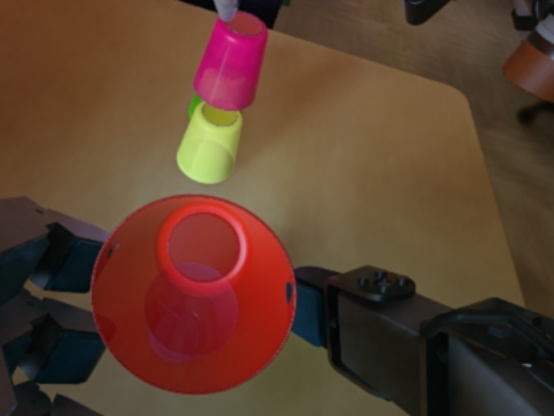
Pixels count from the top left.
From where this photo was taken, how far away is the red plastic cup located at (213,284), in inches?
Approximately 8.9 in.
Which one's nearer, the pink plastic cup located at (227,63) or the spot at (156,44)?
The pink plastic cup located at (227,63).
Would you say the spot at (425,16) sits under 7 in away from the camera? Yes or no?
No.
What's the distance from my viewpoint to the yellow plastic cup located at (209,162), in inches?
Approximately 18.0 in.
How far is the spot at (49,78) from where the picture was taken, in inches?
Approximately 19.2 in.
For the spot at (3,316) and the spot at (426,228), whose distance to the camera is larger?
The spot at (426,228).
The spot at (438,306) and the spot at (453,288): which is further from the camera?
The spot at (453,288).
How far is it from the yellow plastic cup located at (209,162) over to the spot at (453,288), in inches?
Approximately 13.4 in.
